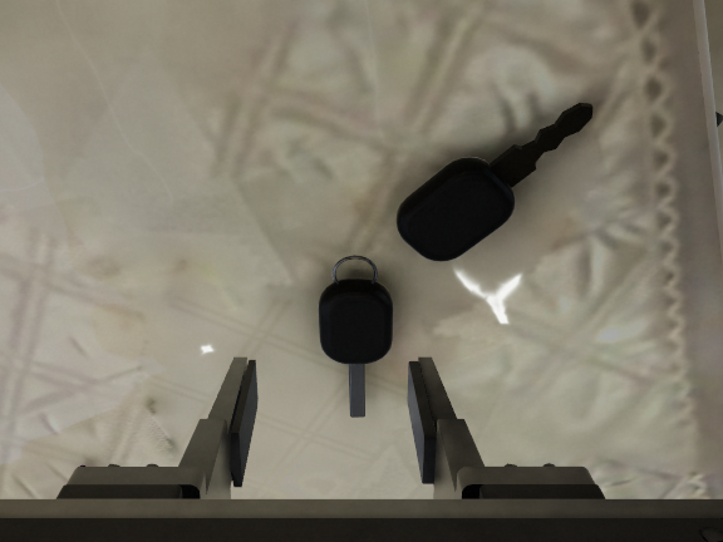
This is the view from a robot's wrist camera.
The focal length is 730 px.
direct distance the black key fob at column 363, row 304–the black car key at column 456, row 226: 4cm.
depth order the black key fob at column 363, row 304 vs pixel column 359, row 517 - farther: The black key fob at column 363, row 304.
pixel column 458, row 536 range from camera: 13cm.
pixel column 186, row 463 vs pixel column 596, row 527 depth delta: 3cm.
